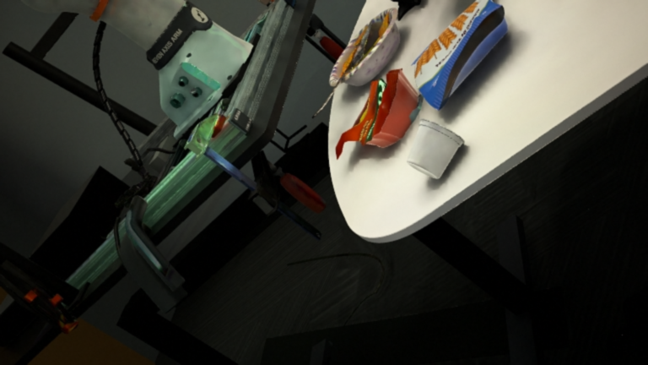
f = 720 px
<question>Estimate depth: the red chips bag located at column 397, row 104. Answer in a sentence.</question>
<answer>I'd say 849 millimetres.</answer>
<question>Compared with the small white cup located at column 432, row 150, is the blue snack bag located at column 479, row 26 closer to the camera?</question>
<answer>No.</answer>
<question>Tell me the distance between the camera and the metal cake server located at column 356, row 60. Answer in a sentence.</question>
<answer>The depth is 1100 millimetres.</answer>
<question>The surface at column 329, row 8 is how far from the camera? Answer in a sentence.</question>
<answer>It's roughly 2841 millimetres from the lens.</answer>
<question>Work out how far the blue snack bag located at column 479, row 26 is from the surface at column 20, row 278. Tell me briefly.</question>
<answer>Around 881 millimetres, point to point.</answer>
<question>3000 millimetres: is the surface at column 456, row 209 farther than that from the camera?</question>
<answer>No.</answer>
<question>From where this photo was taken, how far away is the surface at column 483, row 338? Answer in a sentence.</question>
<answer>Its depth is about 1714 millimetres.</answer>
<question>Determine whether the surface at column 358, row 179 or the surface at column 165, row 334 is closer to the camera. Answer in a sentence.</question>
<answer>The surface at column 358, row 179 is closer.</answer>
